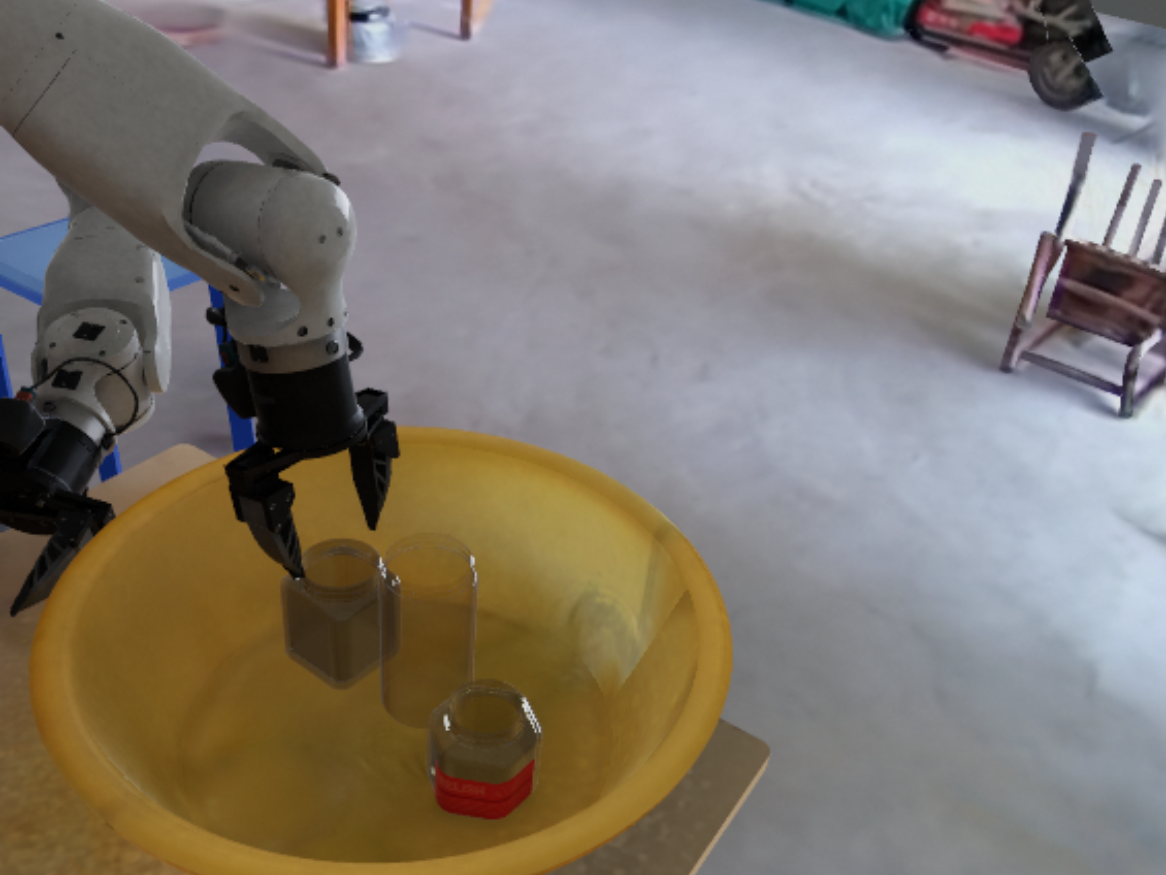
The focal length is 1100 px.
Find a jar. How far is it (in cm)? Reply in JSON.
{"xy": [444, 599], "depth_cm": 80.3}
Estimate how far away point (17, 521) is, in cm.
92.0
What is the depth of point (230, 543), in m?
0.900
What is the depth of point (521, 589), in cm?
99.1
